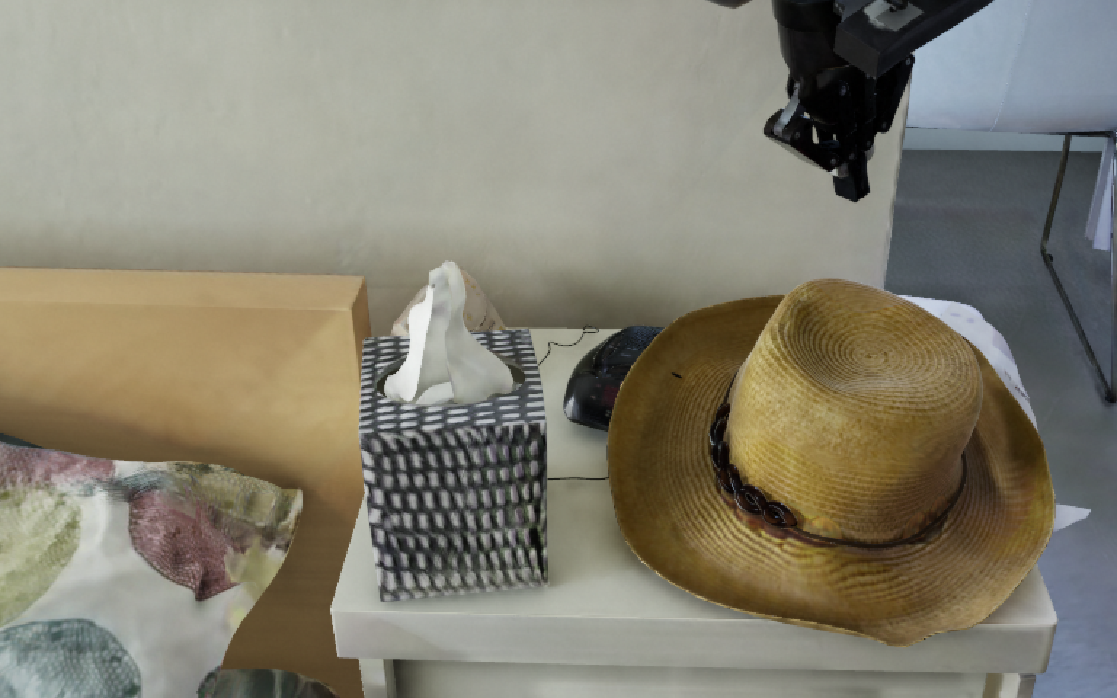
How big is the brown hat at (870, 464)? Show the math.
True span ≈ 30.6 cm
Edges: (615, 401), (1055, 511)
Apparent span = √((1055 - 615)² + (511 - 401)²) = 454 px
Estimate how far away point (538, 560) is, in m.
0.851
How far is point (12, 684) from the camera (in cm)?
87.6
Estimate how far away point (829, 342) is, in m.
0.873
